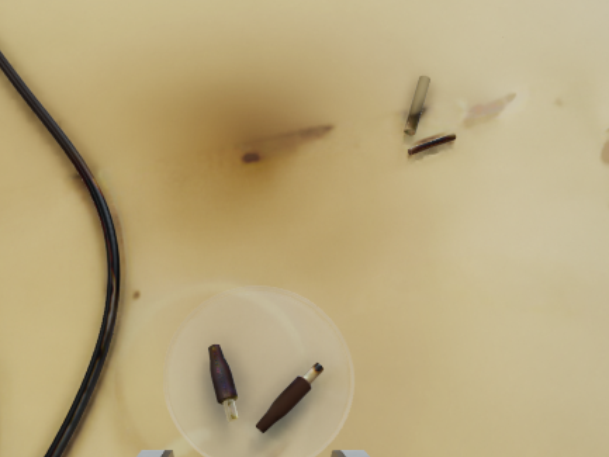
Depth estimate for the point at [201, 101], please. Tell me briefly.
Roughly 36.5 centimeters.
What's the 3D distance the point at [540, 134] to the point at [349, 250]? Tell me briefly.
Just about 14.4 centimeters.
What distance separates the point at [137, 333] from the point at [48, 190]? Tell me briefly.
Around 10.2 centimeters, point to point.
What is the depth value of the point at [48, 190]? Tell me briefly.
Somewhere near 32.5 centimeters.
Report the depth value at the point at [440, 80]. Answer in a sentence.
It's 39.2 centimeters away.
